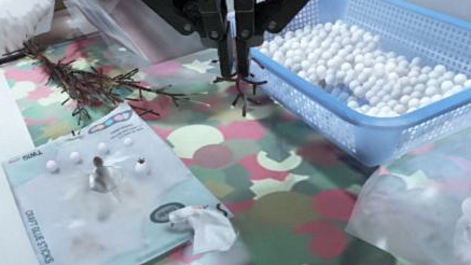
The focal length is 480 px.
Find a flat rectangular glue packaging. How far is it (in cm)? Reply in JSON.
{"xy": [71, 243], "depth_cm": 37.0}
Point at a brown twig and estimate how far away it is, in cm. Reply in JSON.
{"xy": [237, 72], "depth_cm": 35.2}
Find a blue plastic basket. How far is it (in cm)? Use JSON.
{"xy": [369, 141], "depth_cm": 38.4}
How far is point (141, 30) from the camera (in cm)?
58.0
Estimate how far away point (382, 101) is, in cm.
47.0
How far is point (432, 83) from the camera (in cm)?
46.2
